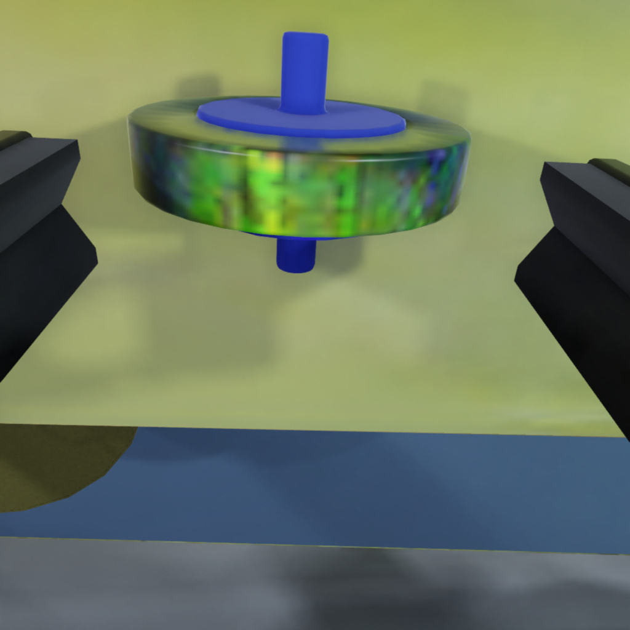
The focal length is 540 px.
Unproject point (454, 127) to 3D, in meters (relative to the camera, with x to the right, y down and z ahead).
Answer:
(0.026, -0.034, 0.100)

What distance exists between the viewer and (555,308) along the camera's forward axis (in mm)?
83

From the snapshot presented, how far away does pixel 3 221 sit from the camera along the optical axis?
0.068 m

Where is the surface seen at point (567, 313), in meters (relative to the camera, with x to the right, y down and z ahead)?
(0.037, 0.000, 0.080)

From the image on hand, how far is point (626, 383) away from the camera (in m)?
0.065

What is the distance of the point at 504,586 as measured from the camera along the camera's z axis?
0.072 feet

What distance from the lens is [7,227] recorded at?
7.1cm

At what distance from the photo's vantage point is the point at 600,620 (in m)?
0.022

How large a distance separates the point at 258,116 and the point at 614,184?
2.19 inches

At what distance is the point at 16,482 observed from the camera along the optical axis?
0.736 metres

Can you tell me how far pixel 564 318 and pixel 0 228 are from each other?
3.06 inches

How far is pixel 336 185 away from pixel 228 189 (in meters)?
0.015

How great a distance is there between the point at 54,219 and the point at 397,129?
0.191 feet

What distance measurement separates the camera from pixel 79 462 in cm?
71.8

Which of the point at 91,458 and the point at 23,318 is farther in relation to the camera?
the point at 91,458

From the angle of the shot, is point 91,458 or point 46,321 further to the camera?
point 91,458

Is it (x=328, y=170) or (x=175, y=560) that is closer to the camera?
(x=175, y=560)
